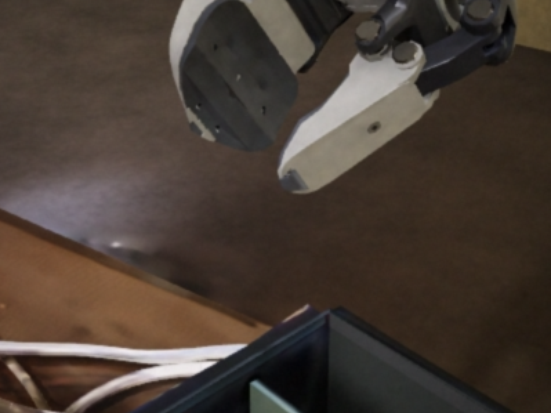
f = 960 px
<question>the spot at (265, 341) vs the spot at (542, 209), which is further away</question>
<answer>That's the spot at (542, 209).</answer>
<question>distance from camera to the spot at (46, 220)?</question>
<answer>Estimated at 2.04 m.</answer>
<question>How far does the camera sit from the spot at (90, 181)?</question>
<answer>Around 2.19 m.</answer>
<question>Kindly provide the distance between the spot at (542, 209) and the spot at (188, 212).</question>
<answer>That's roughly 0.78 m.</answer>
<question>How far does the spot at (177, 206) lie from the point of view of this shot?</question>
<answer>Estimated at 2.10 m.</answer>
<question>How far away does the spot at (55, 169) sit from the point where this was shot?</question>
<answer>2.23 m.</answer>
<question>Give me the range from the camera to the spot at (188, 212).</question>
<answer>Roughly 2.08 m from the viewpoint.</answer>
